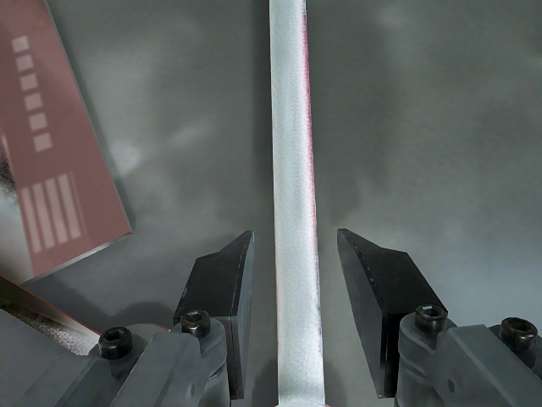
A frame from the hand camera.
Q: What's the depth to pixel <281, 32>, in mm?
A: That's 155 mm.
Q: What's the depth to the large silver combination wrench at pixel <305, 342>, in mm?
A: That's 128 mm.
Q: What's the depth to pixel <52, 258>, in mm?
A: That's 136 mm.
